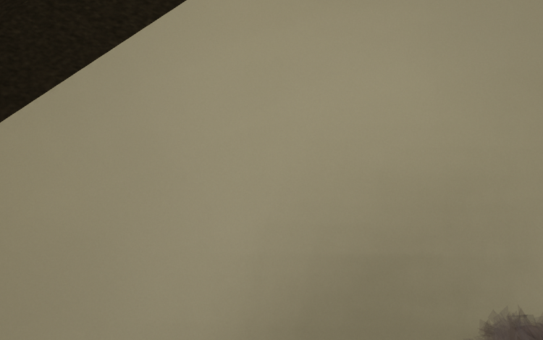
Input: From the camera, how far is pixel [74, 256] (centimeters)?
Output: 36.2 centimeters.
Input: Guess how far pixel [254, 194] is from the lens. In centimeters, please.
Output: 38.3 centimeters.
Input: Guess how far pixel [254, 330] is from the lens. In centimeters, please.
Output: 32.9 centimeters.
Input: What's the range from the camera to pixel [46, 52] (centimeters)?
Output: 168.5 centimeters.
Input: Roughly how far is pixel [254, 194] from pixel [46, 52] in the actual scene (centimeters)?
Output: 140.7 centimeters.
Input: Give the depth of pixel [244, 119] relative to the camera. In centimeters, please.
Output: 42.1 centimeters.
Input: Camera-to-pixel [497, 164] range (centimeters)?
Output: 39.0 centimeters.
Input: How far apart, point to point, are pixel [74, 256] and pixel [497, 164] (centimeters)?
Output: 21.6 centimeters.
